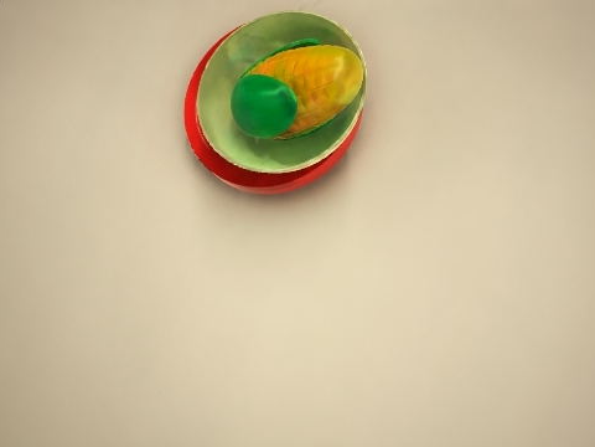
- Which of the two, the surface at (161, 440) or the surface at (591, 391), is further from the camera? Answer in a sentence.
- The surface at (161, 440) sits farther back.
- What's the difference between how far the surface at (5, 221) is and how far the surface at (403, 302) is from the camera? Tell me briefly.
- Looks like 0.070 meters.
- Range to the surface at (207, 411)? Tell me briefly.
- Estimated at 0.275 meters.
